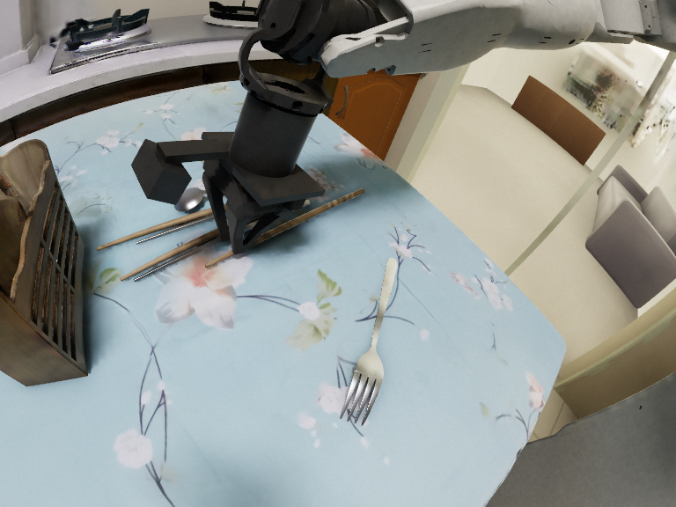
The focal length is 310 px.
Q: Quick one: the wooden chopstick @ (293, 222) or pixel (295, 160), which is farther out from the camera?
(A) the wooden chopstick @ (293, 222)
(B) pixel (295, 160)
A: (A) the wooden chopstick @ (293, 222)
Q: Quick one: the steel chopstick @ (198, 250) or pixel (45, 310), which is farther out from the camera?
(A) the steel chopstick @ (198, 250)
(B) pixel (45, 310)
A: (A) the steel chopstick @ (198, 250)
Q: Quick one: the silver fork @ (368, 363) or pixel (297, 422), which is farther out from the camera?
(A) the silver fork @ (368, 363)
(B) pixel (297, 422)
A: (A) the silver fork @ (368, 363)
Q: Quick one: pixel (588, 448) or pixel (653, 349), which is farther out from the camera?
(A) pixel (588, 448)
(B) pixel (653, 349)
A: (B) pixel (653, 349)
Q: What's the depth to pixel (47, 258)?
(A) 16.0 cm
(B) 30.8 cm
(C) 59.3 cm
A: (A) 16.0 cm
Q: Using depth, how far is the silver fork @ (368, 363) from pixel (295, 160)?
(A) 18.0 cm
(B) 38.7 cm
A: (A) 18.0 cm
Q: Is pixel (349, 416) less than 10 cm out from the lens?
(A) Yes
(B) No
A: (B) No
